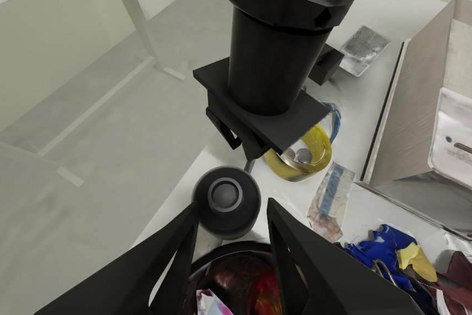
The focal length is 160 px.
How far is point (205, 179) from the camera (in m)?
0.139
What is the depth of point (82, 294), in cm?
4.3
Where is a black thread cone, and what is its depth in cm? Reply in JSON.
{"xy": [228, 218], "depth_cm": 12.9}
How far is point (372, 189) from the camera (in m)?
0.259
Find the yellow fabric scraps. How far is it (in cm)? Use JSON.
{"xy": [413, 256], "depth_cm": 21.8}
